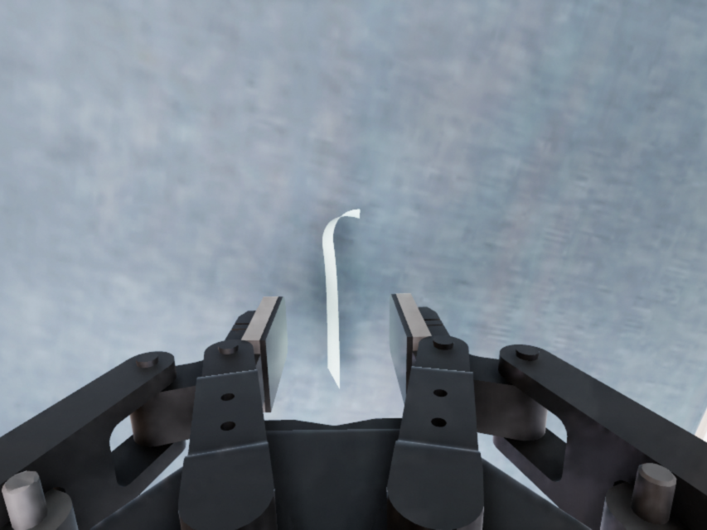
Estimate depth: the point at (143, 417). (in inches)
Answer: 4.1 inches
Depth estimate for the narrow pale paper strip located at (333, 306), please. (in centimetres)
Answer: 17.9 centimetres
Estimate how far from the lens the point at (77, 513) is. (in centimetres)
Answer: 8.4 centimetres
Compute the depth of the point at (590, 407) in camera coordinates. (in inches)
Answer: 3.5 inches
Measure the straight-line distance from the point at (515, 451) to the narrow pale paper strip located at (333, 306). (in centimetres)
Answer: 8.9 centimetres
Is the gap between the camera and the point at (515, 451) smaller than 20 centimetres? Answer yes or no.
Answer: yes
